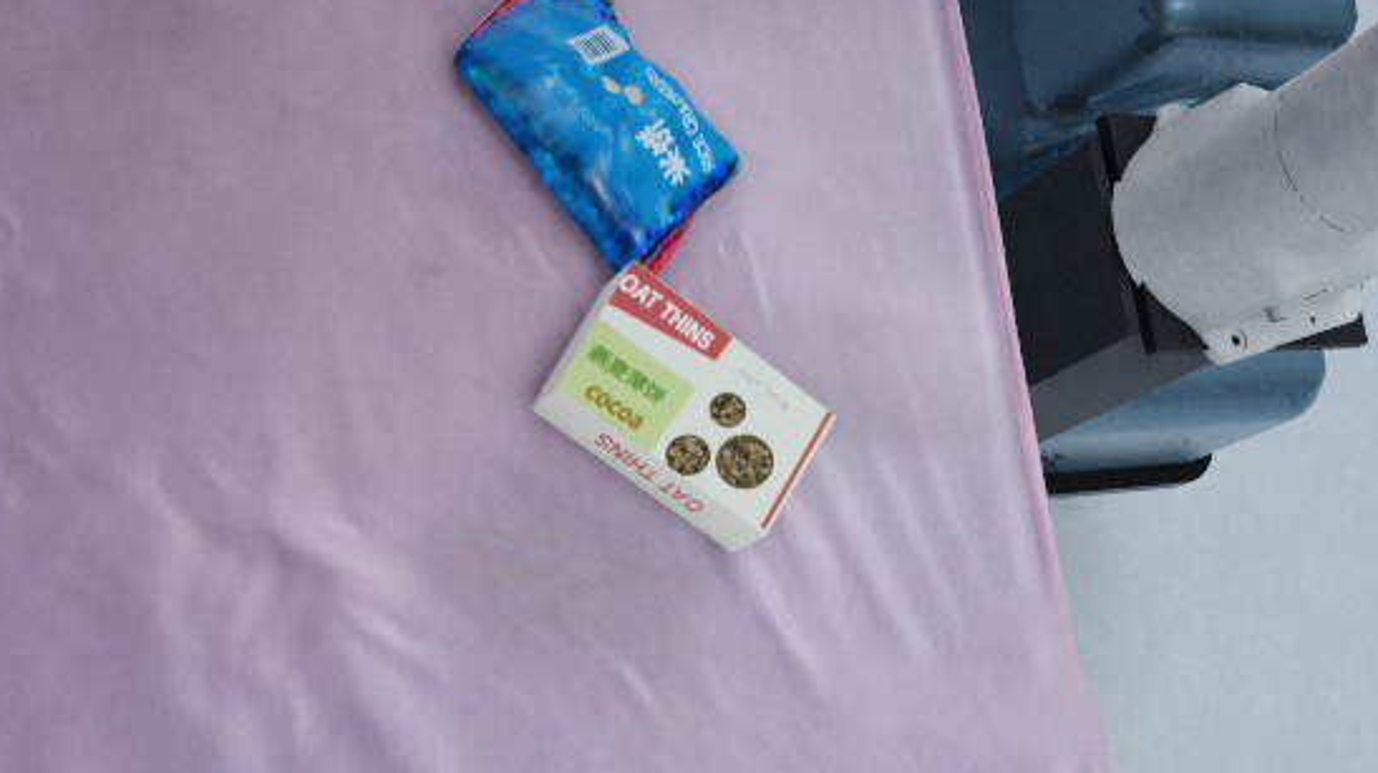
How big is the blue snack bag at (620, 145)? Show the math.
Physical size ~ 16.5 cm
Endpoints: (501, 0), (689, 228)
Size in pixels = sqrt((689 - 501)**2 + (228 - 0)**2) = 296 px
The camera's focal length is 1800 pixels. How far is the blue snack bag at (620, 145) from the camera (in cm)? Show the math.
Depth = focal length * physical size / size in pixels = 1800 * 16.5 / 296 = 100.3 cm
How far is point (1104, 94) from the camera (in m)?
1.36
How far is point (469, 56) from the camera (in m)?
1.00
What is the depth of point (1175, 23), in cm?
127.7
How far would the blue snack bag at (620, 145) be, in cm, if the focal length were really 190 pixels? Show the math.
Depth = focal length * physical size / size in pixels = 190 * 16.5 / 296 = 10.6 cm
